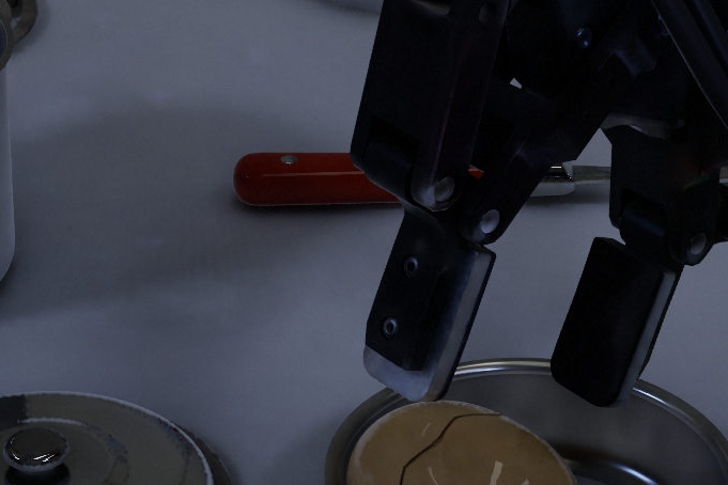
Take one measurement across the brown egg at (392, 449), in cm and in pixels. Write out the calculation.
Actual size ≈ 3.3 cm
Opposite edges: (346, 481), (462, 402)
Size in the image = √((462 - 346)² + (481 - 402)²) = 140 px
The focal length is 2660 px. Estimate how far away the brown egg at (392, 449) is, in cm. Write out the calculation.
Depth = focal length × actual size / size in the image = 2660 × 3.3 / 140 = 62.7 cm
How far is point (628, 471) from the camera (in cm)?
66.8
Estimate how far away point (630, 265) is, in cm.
62.5
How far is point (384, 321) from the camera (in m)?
0.578
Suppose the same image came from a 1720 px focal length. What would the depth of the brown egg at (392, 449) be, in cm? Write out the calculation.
Depth = focal length × actual size / size in the image = 1720 × 3.3 / 140 = 40.5 cm
